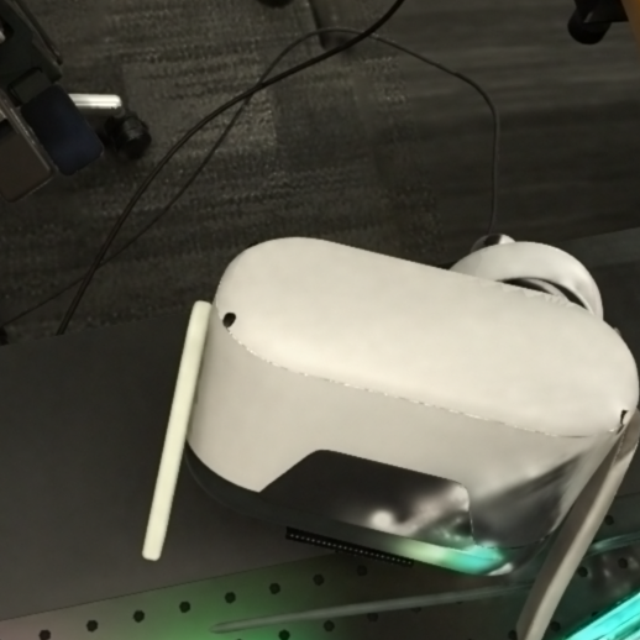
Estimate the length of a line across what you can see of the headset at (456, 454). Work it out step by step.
Real span ≈ 19.4 cm
Opposite edges: (176, 383), (615, 494)
Span in the image = √((615 − 176)² + (494 − 383)²) = 453 px
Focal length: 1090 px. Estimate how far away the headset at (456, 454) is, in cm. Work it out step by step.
Distance = focal length × real span / span in the image = 1090 × 19.4 / 453 = 46.7 cm
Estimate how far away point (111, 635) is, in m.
0.588
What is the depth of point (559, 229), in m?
1.588
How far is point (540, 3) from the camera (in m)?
1.753
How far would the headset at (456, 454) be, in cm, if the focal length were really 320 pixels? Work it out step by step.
Distance = focal length × real span / span in the image = 320 × 19.4 / 453 = 13.7 cm
